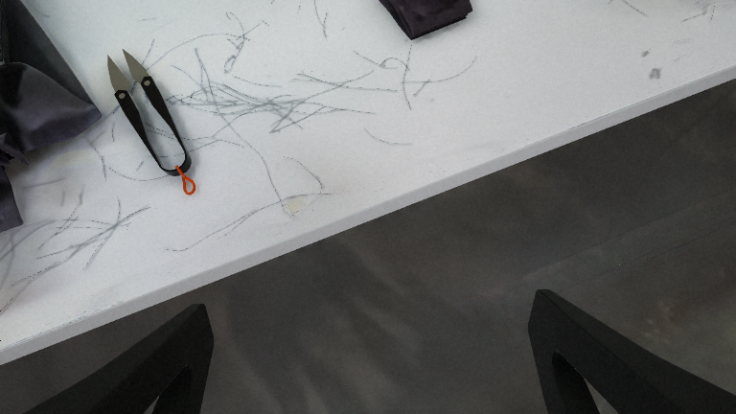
The spot at (75, 59) vs the spot at (220, 264), which is nearer the lens? Answer in a sentence. -> The spot at (220, 264) sits closer.
How far away does the black thread snips at (149, 89) sit from the point where this was shot? (in millimeters) Tell me briefly. -> Looks like 293 mm.
Which one's further back, the spot at (333, 19) or the spot at (2, 269)? Answer in a sentence. -> The spot at (333, 19) is further.
